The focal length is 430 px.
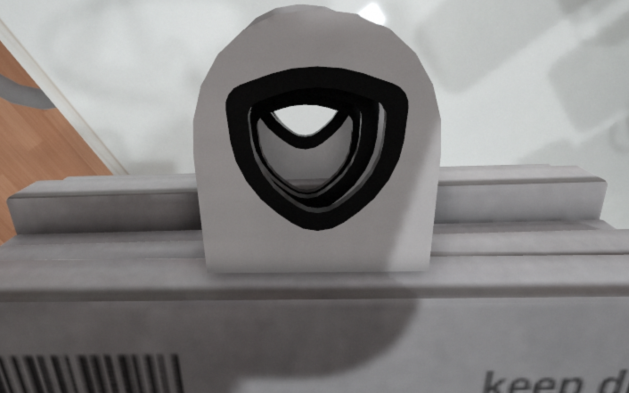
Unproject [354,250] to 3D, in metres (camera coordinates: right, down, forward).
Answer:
(0.004, 0.006, 0.043)

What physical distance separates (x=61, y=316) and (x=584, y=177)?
0.230ft

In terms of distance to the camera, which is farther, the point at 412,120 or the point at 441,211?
the point at 441,211

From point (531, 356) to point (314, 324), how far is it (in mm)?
22

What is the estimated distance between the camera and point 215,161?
40mm

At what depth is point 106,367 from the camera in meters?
0.043

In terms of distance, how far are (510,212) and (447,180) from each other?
11mm

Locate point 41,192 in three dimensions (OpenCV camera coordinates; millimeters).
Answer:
(-41, -1, 65)

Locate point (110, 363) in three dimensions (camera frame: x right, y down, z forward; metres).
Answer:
(-0.020, 0.017, 0.043)

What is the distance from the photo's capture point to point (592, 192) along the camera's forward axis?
6.3 centimetres

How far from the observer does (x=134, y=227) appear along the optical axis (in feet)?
0.213

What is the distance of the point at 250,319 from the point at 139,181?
38mm

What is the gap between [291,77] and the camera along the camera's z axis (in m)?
0.037

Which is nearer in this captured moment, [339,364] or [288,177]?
[339,364]

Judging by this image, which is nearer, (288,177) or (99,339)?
(99,339)

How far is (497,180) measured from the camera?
64mm

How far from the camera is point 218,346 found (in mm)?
42

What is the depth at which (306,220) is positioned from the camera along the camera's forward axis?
0.138ft

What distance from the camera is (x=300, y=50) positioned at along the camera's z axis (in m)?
0.036
